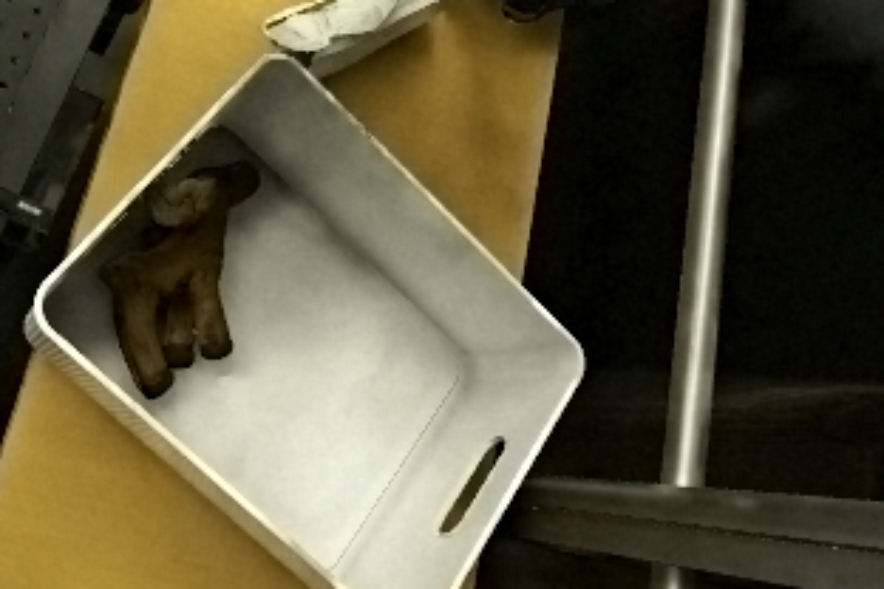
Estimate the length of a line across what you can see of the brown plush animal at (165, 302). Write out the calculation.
True size ≈ 18.9 cm
Opposite edges: (149, 399), (187, 175)
Size in the image = √((187 - 149)² + (399 - 175)²) = 227 px
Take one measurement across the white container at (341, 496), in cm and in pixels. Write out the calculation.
True size ≈ 30.0 cm
Opposite edges: (203, 492), (461, 226)
Size in the image = √((461 - 203)² + (492 - 226)²) = 371 px
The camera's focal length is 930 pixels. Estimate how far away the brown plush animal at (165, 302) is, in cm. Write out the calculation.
Distance from the camera = focal length · true size / size in the image = 930 · 18.9 / 227 = 77.4 cm
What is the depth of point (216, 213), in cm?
80.9
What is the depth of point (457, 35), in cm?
103.1
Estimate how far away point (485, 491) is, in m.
0.772
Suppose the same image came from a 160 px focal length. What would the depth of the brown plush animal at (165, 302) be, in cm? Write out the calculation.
Distance from the camera = focal length · true size / size in the image = 160 · 18.9 / 227 = 13.3 cm
